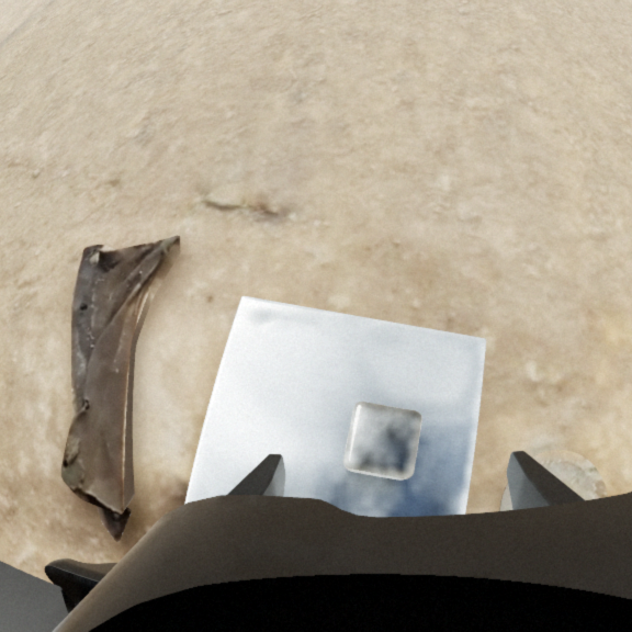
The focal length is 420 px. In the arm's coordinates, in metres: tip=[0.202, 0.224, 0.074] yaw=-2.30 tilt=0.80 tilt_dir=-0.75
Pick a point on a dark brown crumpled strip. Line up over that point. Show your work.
Dark brown crumpled strip: pixel (97, 441)
Where the gripper would land: (393, 470)
Gap right in the picture ≈ -0.183 m
Gap up in the picture ≈ 0.007 m
Picture right, in the arm's axes = (cos(yaw), sin(yaw)) = (cos(-2.30), sin(-2.30)) = (-0.666, -0.746)
Picture up, in the arm's axes = (-sin(yaw), cos(yaw)) = (0.746, -0.666)
Move = gap right · picture right + gap up · picture up = -0.183 · (-0.666, -0.746) + 0.007 · (0.746, -0.666) = (0.127, 0.132) m
Goal = tip + move = (0.202, 0.224) + (0.127, 0.132) = (0.329, 0.356) m
Length of the move = √(0.127² + 0.132²) = 0.183 m
Already lined up (within 0.02 m)? 0.183 ≥ 0.02, so no
